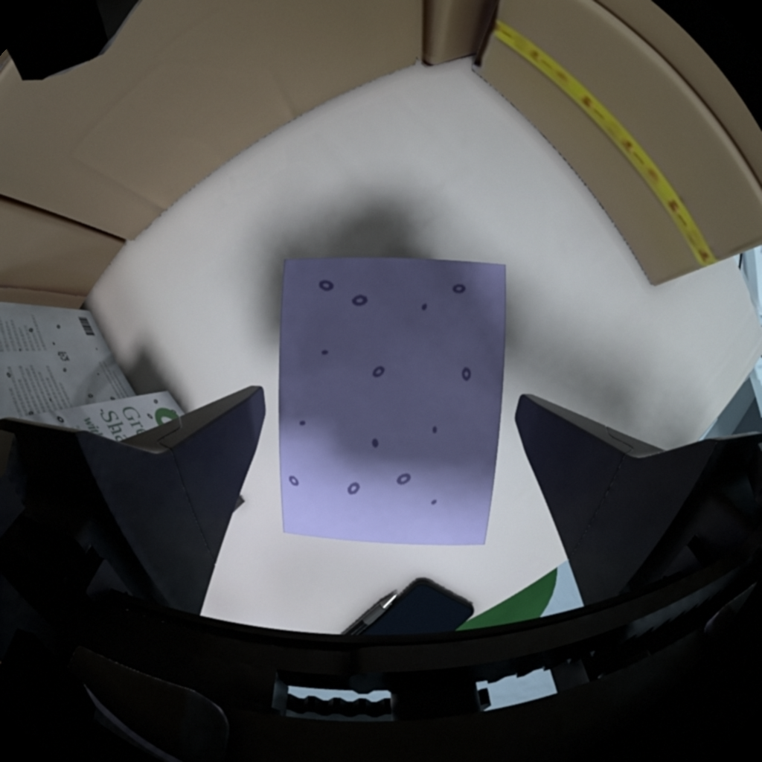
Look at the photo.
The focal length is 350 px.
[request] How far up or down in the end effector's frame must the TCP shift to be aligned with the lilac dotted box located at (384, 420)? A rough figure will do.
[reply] 1 cm down
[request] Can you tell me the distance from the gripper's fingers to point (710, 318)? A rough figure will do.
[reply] About 37 cm
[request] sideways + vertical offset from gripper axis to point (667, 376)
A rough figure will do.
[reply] 27 cm right and 5 cm down
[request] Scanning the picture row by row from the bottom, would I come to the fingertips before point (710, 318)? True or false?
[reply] True
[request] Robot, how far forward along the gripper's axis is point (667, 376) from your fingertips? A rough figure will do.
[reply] About 12 cm
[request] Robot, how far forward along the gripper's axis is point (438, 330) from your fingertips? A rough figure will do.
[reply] About 2 cm
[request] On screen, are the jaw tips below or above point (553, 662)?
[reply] Above
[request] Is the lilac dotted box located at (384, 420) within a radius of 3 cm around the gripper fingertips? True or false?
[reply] True
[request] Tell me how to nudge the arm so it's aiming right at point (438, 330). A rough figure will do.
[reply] 2 cm right and 2 cm up
